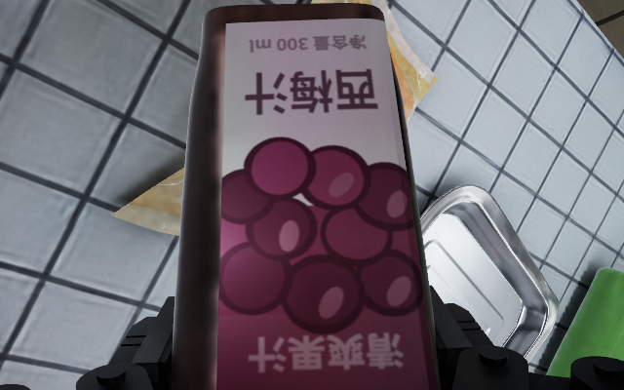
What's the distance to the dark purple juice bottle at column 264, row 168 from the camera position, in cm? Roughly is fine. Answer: Maybe 13 centimetres.
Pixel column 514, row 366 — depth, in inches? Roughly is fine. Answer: Around 4 inches.
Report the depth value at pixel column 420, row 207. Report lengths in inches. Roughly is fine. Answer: 15 inches from the camera.
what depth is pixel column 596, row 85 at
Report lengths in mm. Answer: It's roughly 431 millimetres from the lens.
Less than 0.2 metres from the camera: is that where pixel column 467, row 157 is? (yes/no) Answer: No
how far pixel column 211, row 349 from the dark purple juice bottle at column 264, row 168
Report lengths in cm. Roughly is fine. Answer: ~4 centimetres
